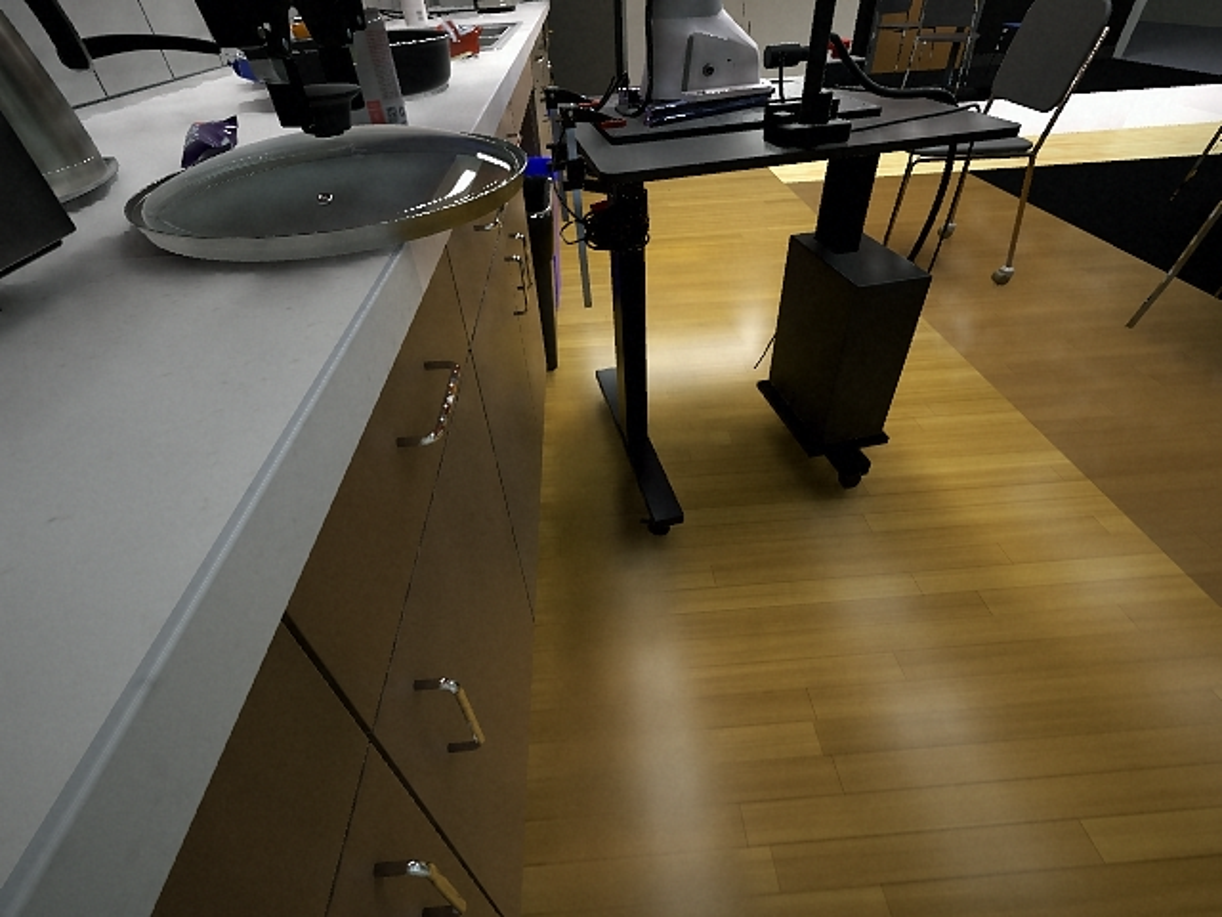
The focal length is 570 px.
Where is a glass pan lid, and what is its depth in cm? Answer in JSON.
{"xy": [237, 214], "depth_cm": 33.5}
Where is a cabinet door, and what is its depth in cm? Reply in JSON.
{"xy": [476, 702], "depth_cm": 55.9}
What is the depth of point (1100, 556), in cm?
119.7
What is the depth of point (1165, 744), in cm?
91.5
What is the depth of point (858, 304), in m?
1.102
